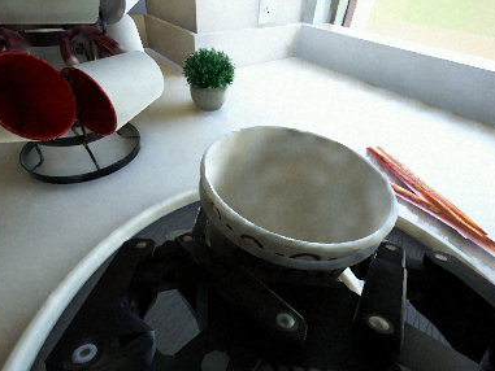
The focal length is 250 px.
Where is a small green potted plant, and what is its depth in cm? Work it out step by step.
Pixel: (218, 77)
Endpoints: (189, 88), (233, 66)
Span in pixels = √((233 − 189)² + (88 − 66)²) = 49 px
Actual span ≈ 10.7 cm
Distance from the camera = focal length × actual span / span in pixels = 250 × 10.7 / 49 = 54.6 cm
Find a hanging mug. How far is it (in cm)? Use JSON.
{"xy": [134, 88], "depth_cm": 32.6}
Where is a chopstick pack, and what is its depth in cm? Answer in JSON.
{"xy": [378, 153], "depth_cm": 47.8}
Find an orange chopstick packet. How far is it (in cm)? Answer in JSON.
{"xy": [474, 234], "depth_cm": 33.4}
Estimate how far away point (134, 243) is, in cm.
10.7
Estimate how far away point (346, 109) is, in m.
0.63
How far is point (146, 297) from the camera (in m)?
0.11
